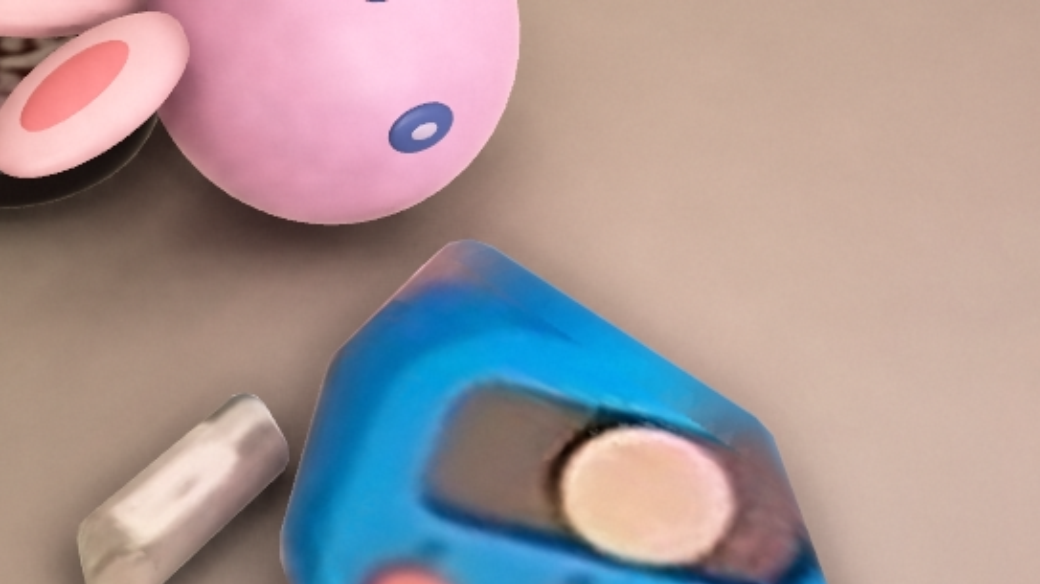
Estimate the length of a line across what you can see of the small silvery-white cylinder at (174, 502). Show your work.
Real size ≈ 1.2 cm
Edges: (143, 469), (209, 539)
Size in the image = √((209 - 143)² + (539 - 469)²) = 96 px
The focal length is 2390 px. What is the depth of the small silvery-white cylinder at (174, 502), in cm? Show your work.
Depth = focal length · real size / size in the image = 2390 · 1.2 / 96 = 29.9 cm
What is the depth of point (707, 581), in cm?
27.6
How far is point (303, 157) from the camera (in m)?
0.305
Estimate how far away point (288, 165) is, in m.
0.306
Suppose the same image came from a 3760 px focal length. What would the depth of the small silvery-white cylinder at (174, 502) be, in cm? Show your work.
Depth = focal length · real size / size in the image = 3760 · 1.2 / 96 = 47.0 cm
